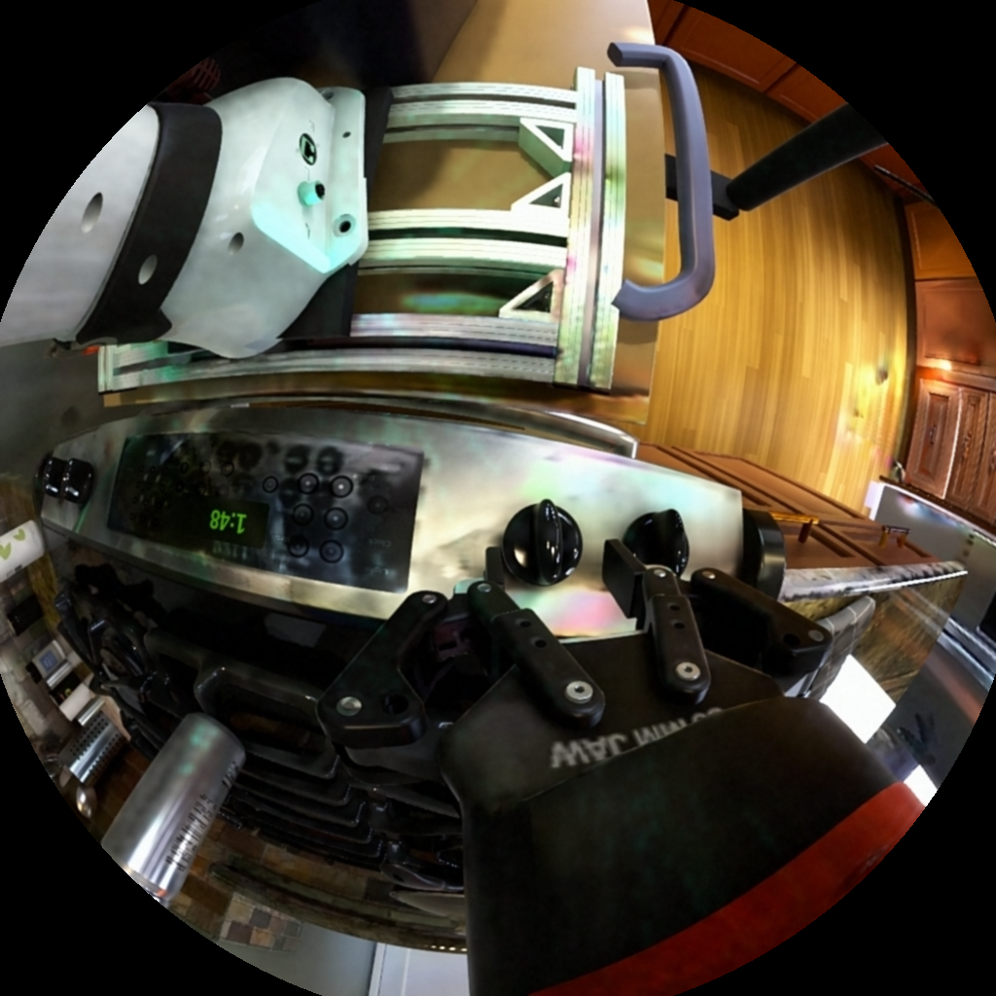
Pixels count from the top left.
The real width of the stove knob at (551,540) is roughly 46 mm.
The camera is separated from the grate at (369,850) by 262 mm.
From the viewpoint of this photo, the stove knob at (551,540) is 176 mm away.
